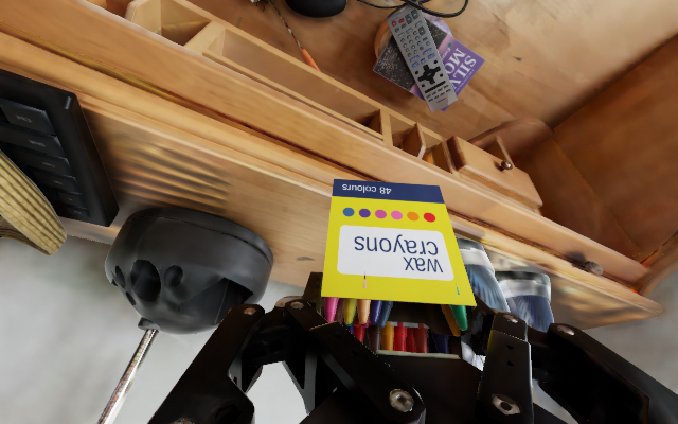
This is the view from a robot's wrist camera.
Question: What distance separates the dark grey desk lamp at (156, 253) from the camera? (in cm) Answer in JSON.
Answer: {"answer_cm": 23.1}

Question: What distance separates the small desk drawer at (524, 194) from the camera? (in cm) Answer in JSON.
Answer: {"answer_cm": 48.7}

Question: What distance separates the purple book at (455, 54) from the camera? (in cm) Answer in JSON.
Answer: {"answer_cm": 44.9}

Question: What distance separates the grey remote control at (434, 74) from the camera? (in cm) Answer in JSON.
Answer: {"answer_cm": 46.2}

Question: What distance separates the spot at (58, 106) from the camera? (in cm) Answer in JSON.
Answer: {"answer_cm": 15.5}

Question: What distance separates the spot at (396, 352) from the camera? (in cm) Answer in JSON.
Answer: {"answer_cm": 9.0}

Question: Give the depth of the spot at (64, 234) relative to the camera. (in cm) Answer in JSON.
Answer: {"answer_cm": 23.6}

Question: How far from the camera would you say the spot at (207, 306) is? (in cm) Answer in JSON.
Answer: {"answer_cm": 27.1}

